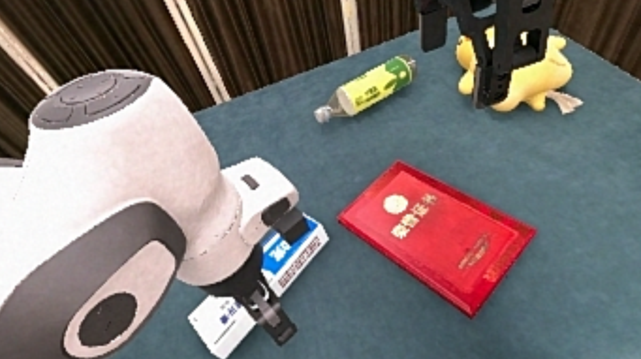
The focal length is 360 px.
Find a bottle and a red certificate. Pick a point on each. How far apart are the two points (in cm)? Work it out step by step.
Bottle: at (406, 70), depth ≈ 69.5 cm
Red certificate: at (437, 220), depth ≈ 52.0 cm
Difference in the image plane ≈ 26.7 cm
Depth difference = 69.5 − 52.0 = 17.5 cm
Total distance = √(difference in the image plane² + depth difference²) = √(26.7² + 17.5²) = 31.9 cm
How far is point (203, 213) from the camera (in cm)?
25.1
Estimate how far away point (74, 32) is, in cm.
115.1
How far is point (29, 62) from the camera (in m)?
1.232
